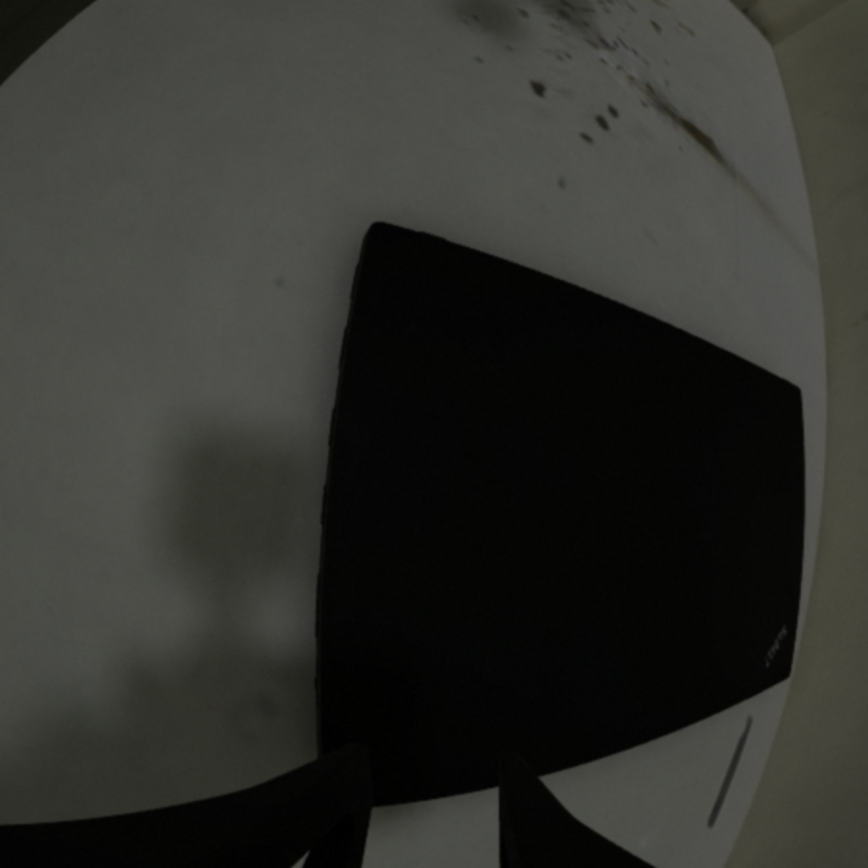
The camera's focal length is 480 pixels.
TCP correction for the black closed laptop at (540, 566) = right: 3 cm / up: 2 cm
the spot at (491, 626) left or right of hand = right
fingertip advance needed to reach the black closed laptop = 10 cm
fingertips to the spot at (413, 283) along approach axis = 9 cm
Camera frame vertical offset sign from the tool axis for the spot at (413, 283) = up
fingertip-to-spot at (712, 438) lateral offset = right: 13 cm
